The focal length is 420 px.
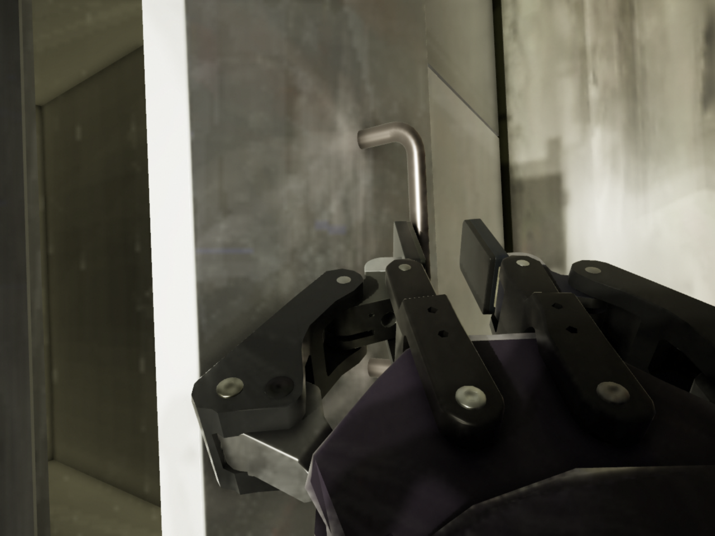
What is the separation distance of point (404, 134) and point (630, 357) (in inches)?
4.29

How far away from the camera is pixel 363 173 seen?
181mm

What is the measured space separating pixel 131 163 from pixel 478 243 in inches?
13.97

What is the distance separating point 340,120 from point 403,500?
0.142 m

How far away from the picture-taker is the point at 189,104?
0.109 metres

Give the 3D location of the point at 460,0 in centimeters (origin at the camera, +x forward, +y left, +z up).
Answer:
(62.8, -15.5, 40.3)

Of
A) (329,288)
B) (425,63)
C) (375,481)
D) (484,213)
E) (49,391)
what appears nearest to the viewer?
(375,481)

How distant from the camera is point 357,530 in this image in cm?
6.1

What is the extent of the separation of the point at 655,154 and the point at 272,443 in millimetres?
812

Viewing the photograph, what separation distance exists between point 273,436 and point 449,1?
66.6 cm

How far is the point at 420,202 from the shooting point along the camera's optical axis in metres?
0.163

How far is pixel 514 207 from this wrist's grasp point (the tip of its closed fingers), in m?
0.691

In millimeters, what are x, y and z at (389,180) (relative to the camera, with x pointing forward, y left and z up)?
(201, -15, 42)

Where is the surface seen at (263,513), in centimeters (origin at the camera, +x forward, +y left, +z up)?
(12.4, 2.8, -7.3)

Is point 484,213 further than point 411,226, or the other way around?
point 484,213

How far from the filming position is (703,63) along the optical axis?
0.646 metres

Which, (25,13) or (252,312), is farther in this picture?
(25,13)

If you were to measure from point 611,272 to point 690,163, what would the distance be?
72.1 cm

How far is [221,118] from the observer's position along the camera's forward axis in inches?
4.64

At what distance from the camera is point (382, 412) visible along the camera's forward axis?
8.0 centimetres

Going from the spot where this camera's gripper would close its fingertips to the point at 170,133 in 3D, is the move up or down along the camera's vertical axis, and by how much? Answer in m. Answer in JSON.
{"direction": "up", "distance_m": 0.026}

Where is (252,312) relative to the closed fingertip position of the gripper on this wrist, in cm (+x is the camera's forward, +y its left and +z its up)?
(-4.7, 6.3, -2.3)

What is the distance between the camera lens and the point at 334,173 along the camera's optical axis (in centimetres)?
16.3

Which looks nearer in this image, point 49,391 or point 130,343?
point 130,343

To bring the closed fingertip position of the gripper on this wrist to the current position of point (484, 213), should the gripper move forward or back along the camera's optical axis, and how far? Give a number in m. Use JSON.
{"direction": "forward", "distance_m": 0.513}

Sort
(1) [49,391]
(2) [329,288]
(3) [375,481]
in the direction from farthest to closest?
1. (1) [49,391]
2. (2) [329,288]
3. (3) [375,481]

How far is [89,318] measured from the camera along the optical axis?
42.8 centimetres
